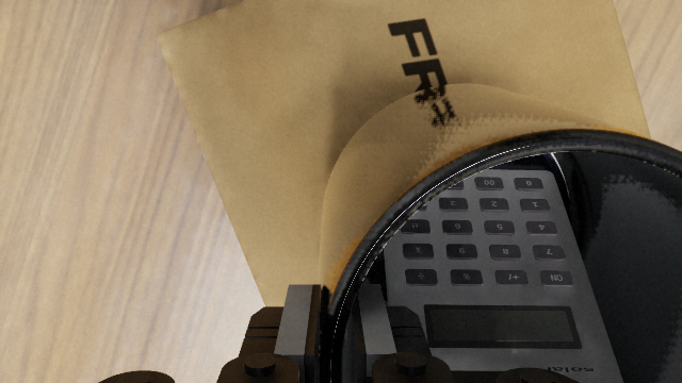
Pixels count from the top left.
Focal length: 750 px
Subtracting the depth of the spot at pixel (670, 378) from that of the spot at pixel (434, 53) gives 8.0 cm.
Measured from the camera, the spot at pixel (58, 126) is 34.9 cm away.
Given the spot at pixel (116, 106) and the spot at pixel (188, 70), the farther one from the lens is the spot at pixel (116, 106).
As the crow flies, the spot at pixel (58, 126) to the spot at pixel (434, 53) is 18.9 cm.
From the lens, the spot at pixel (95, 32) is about 34.1 cm away.
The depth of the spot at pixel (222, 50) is 25.7 cm.
